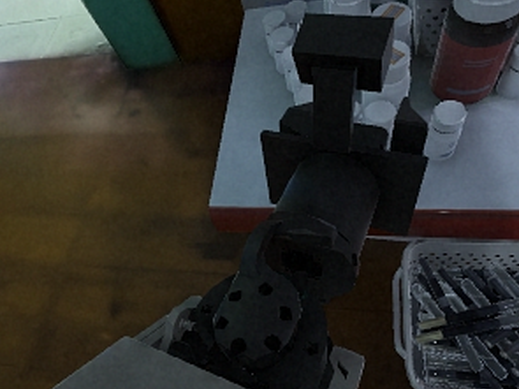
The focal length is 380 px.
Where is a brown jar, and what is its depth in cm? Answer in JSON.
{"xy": [458, 67], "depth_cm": 37.6}
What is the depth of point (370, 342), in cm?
49.8
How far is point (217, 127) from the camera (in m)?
0.716
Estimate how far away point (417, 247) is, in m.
0.445
